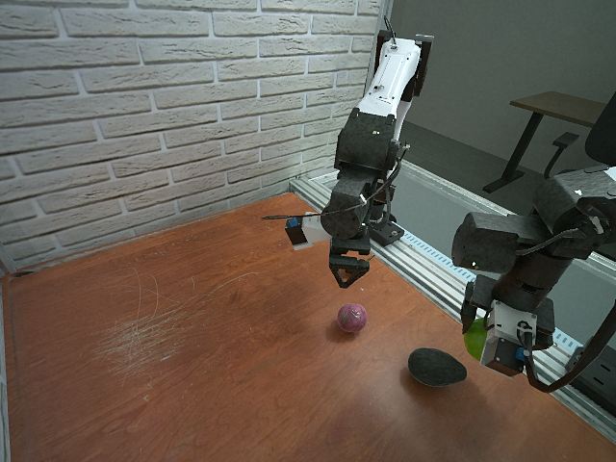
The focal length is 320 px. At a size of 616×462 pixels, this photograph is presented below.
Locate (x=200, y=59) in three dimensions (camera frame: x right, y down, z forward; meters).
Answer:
(-0.232, -0.372, 0.694)

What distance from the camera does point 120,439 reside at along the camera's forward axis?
44.7cm

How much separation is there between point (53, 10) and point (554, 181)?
0.78m

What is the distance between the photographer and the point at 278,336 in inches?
23.48

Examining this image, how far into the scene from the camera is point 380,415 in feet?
1.64

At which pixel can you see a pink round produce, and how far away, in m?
[346,319], 0.578 m

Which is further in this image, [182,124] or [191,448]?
[182,124]

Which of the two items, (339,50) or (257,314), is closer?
(257,314)

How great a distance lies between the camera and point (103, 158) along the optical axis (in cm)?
68.3

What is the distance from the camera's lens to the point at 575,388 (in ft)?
1.86

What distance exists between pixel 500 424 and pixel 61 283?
845mm

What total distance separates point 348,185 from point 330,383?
331mm

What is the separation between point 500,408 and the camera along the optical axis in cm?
52.1

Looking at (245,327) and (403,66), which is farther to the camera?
(245,327)

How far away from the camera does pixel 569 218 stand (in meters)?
0.33

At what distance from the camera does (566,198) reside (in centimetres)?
33.9

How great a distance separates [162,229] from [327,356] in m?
0.53

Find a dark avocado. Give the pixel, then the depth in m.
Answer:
[434, 363], 0.512 m

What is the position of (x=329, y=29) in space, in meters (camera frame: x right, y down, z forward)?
(0.058, -0.538, 0.855)
